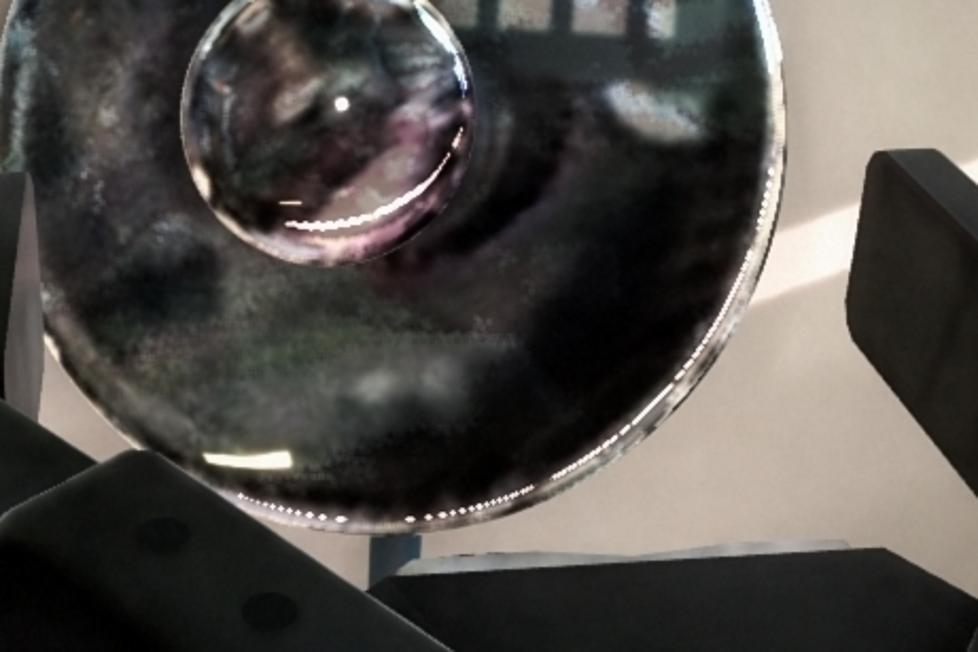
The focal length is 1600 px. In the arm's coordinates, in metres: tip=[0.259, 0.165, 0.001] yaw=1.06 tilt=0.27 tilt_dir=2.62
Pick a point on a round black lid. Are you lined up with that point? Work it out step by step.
Round black lid: at (368, 292)
Going straight down, the gripper lands at: (373, 132)
Offset right in the image ≈ 0.001 m
Offset up in the image ≈ -0.027 m
Image right, in the arm's axes = (cos(yaw), sin(yaw)) = (cos(1.06), sin(1.06)) = (0.489, 0.872)
Image up, in the arm's axes = (-sin(yaw), cos(yaw)) = (-0.872, 0.489)
Move = offset right · image right + offset up · image up = 0.001 · (0.489, 0.872) + (-0.027) · (-0.872, 0.489) = (0.024, -0.012) m
Goal = tip + move = (0.259, 0.165) + (0.024, -0.012) = (0.283, 0.153) m
Distance to move = √(0.024² + (-0.012)²) = 0.027 m
Lined up (within 0.02 m)? 0.027 ≥ 0.02, so no
